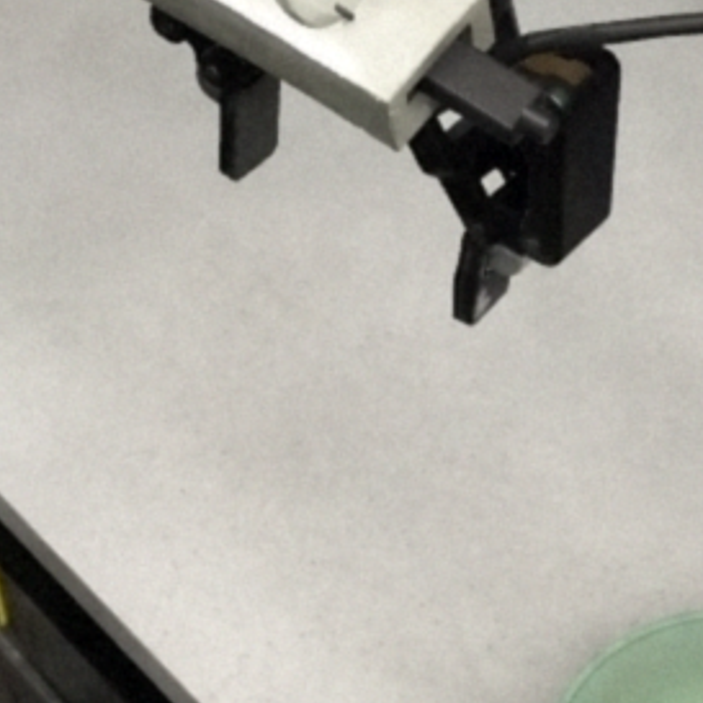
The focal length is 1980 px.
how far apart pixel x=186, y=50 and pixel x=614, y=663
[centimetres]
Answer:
About 58.3 centimetres.
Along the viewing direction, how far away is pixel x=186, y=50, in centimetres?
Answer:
About 126.1 centimetres.
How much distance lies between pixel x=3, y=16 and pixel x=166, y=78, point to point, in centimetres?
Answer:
About 13.1 centimetres.
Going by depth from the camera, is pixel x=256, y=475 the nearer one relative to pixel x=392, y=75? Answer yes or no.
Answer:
No.
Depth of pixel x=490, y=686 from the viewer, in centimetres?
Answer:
About 91.6 centimetres.
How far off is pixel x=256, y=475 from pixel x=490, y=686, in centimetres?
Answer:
About 17.4 centimetres.
